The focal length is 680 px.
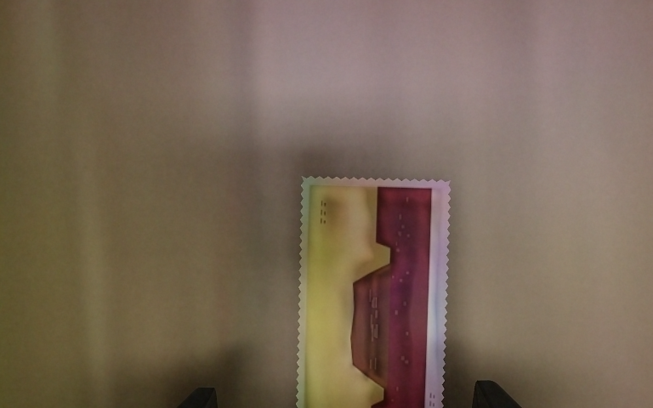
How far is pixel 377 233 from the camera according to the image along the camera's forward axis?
0.463 ft

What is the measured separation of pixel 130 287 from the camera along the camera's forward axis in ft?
0.483

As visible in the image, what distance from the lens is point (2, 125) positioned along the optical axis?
14.7cm

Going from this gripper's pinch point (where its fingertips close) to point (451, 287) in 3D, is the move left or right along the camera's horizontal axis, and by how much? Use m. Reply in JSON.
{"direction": "right", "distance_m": 0.023}

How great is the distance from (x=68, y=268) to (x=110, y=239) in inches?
0.45

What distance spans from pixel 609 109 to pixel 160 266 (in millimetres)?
99

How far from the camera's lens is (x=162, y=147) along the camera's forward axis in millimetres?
145

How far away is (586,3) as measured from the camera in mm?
138

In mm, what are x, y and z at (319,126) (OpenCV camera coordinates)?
(-2, -16, 143)

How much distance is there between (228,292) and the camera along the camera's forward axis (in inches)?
5.74

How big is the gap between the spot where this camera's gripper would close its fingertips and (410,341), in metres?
0.032

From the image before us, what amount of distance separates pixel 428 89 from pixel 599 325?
0.196 ft

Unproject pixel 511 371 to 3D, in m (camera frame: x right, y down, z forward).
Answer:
(0.039, 0.035, 0.143)

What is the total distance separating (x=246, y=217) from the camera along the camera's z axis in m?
0.145

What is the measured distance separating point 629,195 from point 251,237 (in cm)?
7.8

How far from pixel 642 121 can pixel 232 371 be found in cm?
9.9

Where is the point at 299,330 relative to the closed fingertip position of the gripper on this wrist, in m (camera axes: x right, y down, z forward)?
(-0.008, -0.008, 0.031)

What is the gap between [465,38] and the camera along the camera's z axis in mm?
140

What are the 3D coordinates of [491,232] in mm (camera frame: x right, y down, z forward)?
(34, 6, 141)

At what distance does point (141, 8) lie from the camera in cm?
14.4
